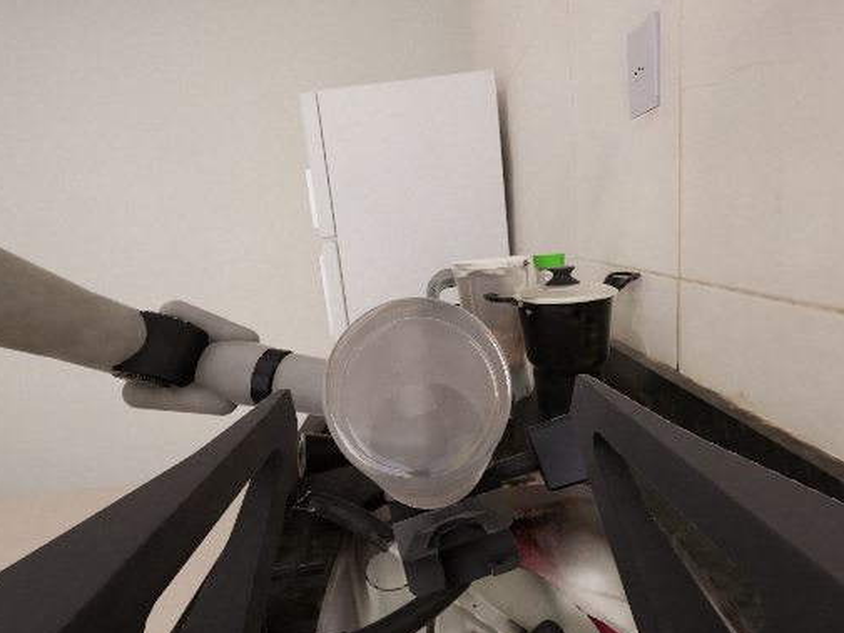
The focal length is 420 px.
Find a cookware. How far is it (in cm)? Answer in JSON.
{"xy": [557, 289], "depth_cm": 61.4}
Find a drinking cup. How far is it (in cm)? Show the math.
Position in the image: (418, 378)
Opposite edges: (373, 480), (459, 307)
Span in pixels = sqrt((459 - 373)**2 + (480 - 307)**2) = 193 px
Actual span ~ 4.7 cm
Distance = focal length * actual span / span in pixels = 420 * 4.7 / 193 = 10.2 cm
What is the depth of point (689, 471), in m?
0.067
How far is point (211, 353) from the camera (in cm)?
44.9
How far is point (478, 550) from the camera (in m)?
0.259
